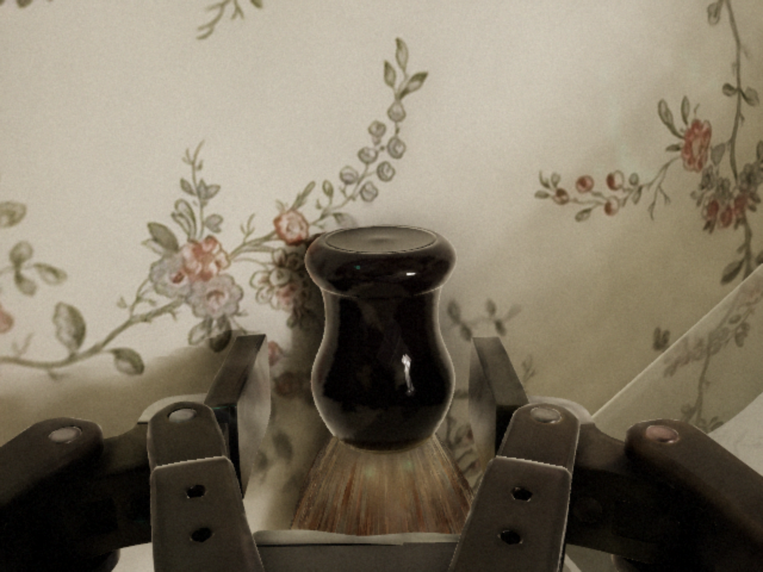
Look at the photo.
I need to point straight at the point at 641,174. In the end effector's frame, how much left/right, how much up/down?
Right: 7.7 centimetres / up: 4.2 centimetres.
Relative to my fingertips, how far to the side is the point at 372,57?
Right: 0.1 centimetres.
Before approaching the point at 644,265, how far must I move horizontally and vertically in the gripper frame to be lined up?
Right: 8.3 centimetres / up: 1.4 centimetres.
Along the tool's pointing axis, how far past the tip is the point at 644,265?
4.3 centimetres.
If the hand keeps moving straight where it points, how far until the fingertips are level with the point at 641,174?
3.9 centimetres.
